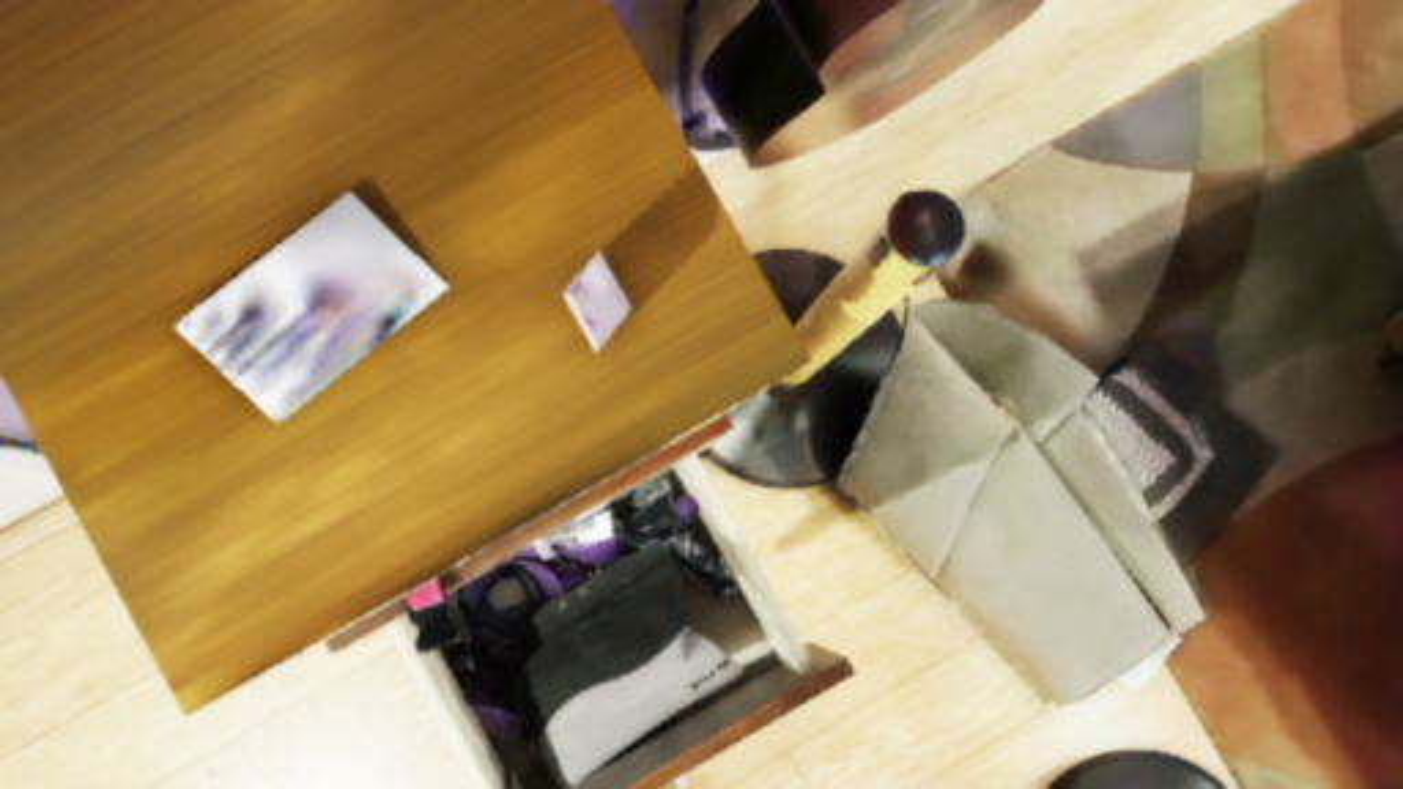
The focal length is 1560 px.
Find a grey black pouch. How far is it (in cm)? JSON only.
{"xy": [593, 672], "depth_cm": 139.9}
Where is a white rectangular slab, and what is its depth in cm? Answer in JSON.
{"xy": [291, 297], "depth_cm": 79.9}
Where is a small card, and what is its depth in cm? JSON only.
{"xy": [598, 289], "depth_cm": 78.7}
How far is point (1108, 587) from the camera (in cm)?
224.3
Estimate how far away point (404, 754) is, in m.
2.232
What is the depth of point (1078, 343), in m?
2.342
